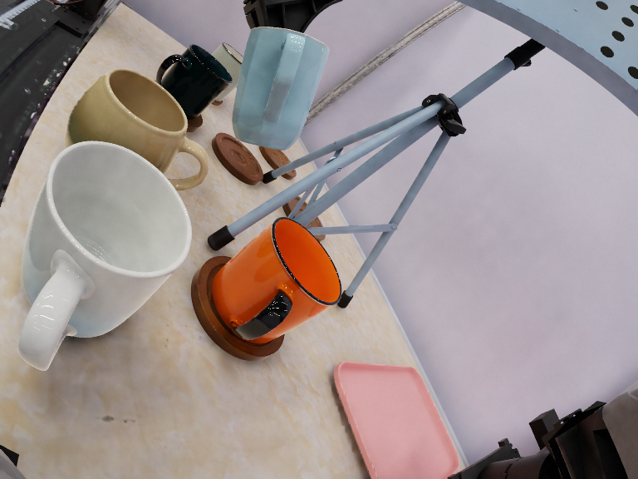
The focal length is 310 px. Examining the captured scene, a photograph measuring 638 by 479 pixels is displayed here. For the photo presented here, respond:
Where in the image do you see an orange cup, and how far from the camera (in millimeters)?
(259, 295), 238 millimeters

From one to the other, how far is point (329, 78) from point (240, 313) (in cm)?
96.7

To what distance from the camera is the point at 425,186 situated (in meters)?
0.771

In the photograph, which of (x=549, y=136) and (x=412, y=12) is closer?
(x=549, y=136)

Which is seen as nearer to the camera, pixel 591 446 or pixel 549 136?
pixel 591 446

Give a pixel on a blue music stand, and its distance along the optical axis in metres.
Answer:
(578,42), 0.238 metres

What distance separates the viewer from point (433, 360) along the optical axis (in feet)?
2.117

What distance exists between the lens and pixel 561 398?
1.505 feet

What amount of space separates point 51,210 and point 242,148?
0.470 metres

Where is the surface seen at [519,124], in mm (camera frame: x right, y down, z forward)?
(518, -297, 660)

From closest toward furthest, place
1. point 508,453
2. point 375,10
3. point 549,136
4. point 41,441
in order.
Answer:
point 41,441 < point 508,453 < point 549,136 < point 375,10

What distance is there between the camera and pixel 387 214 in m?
0.811

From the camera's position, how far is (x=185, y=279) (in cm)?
26.5

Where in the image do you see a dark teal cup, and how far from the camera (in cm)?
(189,84), 37.3 cm

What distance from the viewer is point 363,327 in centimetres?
52.3

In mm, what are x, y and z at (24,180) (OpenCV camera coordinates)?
(-224, -45, 162)

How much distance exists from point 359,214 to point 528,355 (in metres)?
0.561

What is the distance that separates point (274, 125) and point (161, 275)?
18.3 centimetres

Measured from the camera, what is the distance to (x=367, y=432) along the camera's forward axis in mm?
324

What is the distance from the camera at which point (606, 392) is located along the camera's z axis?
15.80 inches

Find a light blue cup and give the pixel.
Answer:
(277,94)

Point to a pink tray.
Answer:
(387, 434)
